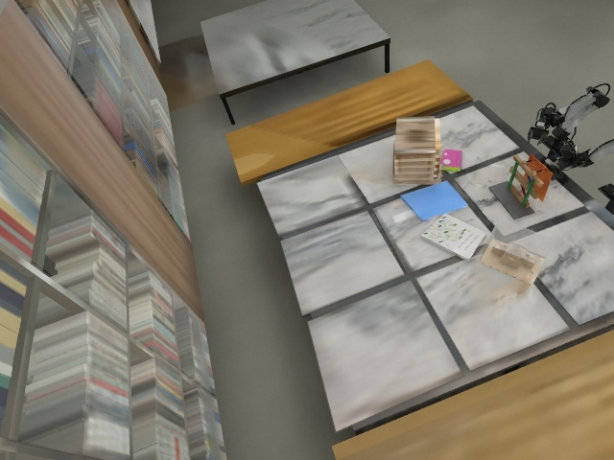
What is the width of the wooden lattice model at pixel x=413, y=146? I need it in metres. 0.29 meters.
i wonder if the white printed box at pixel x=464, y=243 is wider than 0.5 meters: No.
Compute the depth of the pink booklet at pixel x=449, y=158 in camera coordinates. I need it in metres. 2.63 meters.
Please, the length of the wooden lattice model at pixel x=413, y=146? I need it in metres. 0.44 meters.
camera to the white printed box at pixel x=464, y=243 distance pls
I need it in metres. 2.19 meters.
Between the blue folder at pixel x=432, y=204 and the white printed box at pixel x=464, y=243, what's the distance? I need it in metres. 0.34 meters.
